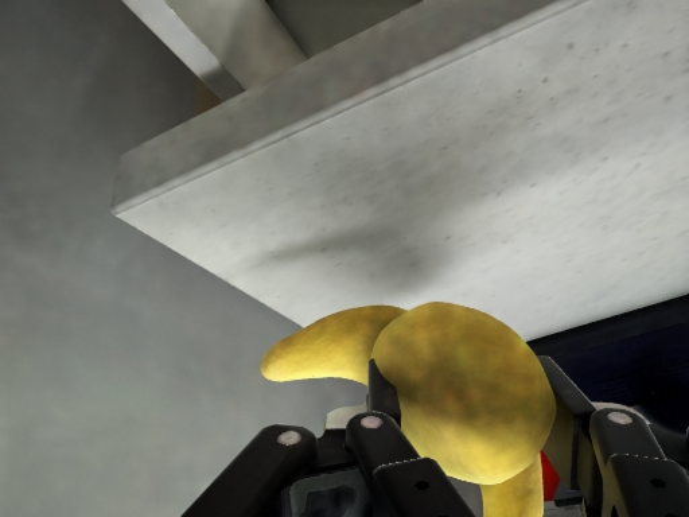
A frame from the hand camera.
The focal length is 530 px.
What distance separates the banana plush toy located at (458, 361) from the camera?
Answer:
130mm
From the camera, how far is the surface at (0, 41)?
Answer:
279mm
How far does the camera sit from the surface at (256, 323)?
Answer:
414mm
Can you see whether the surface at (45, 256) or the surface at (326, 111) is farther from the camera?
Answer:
The surface at (45, 256)
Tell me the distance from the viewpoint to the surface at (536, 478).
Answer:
167mm
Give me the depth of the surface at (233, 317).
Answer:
390mm
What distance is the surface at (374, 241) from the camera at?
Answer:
246mm
